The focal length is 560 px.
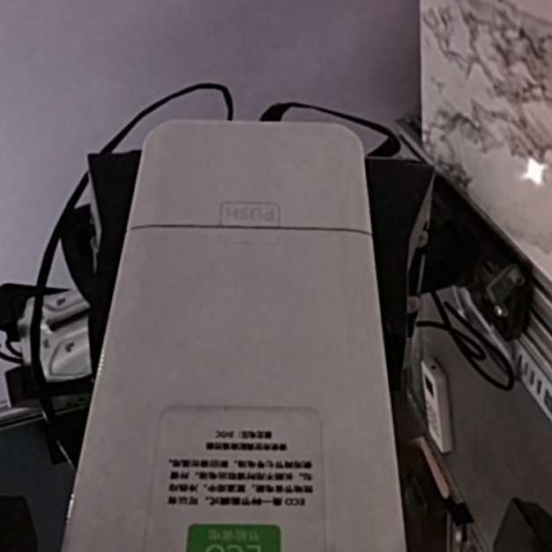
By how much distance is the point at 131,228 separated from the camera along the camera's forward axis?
12.5 cm

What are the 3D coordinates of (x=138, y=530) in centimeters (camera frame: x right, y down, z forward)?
(-2.2, 4.0, 8.8)

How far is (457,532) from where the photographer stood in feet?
2.641

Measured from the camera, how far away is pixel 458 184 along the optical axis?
546mm

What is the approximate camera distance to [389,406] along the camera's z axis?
0.102 meters

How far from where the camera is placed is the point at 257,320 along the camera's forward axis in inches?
4.34

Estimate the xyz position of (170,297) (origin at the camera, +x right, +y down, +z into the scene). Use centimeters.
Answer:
(-2.1, 0.4, 11.3)

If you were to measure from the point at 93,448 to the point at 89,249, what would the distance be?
18.5cm

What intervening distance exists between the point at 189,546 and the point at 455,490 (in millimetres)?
862

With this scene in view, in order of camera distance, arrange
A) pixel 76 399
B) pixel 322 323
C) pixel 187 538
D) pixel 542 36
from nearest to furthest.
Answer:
pixel 187 538 → pixel 322 323 → pixel 542 36 → pixel 76 399

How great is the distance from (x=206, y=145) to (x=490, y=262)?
39.6 centimetres

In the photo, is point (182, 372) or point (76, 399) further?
point (76, 399)

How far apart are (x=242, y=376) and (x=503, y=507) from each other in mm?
666

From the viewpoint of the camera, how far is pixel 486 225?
1.667ft

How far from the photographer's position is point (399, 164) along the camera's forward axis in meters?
0.169

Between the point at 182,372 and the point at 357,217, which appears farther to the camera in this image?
the point at 357,217

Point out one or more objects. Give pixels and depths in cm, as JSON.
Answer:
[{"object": "remote", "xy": [435, 380], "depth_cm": 74.3}]

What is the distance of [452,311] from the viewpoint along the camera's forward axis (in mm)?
536
